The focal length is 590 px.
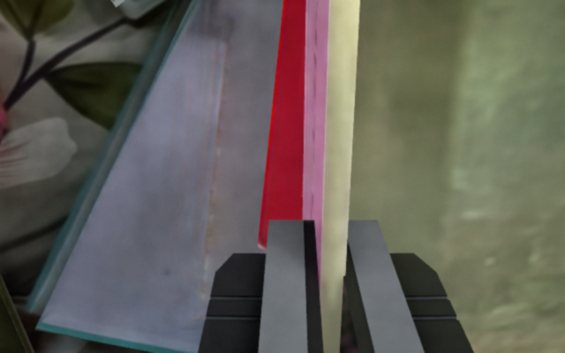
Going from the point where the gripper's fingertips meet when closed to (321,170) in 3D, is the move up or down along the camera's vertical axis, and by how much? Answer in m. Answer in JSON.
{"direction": "up", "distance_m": 0.019}

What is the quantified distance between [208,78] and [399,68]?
0.873 feet

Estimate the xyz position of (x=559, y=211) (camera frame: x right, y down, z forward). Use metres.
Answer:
(0.058, 0.007, 0.123)

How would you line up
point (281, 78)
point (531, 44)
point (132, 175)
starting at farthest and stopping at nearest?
point (132, 175), point (281, 78), point (531, 44)

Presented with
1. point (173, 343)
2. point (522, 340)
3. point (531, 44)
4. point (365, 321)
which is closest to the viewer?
point (365, 321)

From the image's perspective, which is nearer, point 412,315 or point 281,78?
point 412,315

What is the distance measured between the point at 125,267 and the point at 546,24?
34.7cm

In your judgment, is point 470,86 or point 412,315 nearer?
point 412,315

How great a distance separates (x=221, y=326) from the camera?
0.070 m

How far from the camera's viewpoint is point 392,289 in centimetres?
7.0

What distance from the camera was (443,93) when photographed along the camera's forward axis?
0.112 meters

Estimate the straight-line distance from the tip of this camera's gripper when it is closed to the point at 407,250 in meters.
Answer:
0.045

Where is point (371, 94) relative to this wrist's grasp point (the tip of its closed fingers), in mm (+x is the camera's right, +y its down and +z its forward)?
(11, -33, 26)

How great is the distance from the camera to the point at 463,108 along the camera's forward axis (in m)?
0.113

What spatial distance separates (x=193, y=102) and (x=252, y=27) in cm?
5.9

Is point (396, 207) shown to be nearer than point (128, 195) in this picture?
Yes

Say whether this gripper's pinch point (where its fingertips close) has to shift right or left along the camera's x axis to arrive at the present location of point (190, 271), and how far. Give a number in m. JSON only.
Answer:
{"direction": "left", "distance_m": 0.072}

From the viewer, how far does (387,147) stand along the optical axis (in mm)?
117

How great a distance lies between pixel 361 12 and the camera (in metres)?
0.106

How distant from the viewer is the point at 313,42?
0.304ft

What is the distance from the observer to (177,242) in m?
0.409

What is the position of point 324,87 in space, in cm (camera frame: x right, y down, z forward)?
(0.5, -1.1, 7.4)

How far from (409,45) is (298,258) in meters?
0.052

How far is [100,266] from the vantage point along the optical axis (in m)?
0.397

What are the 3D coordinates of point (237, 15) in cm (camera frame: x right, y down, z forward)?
(-2.7, -9.6, 35.3)

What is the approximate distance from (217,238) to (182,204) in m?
0.040

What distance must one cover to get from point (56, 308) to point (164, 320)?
0.253 ft
